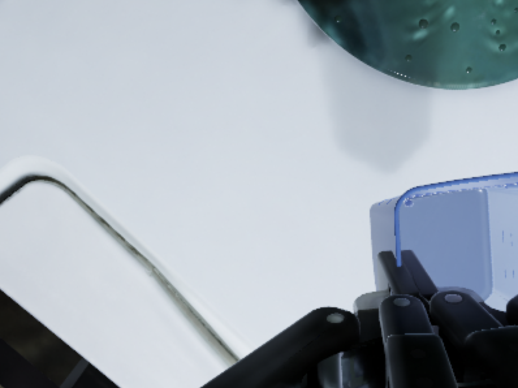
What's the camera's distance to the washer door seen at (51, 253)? 31.8 cm
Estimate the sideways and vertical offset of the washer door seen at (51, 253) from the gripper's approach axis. left by 19.9 cm, then down by 4.8 cm
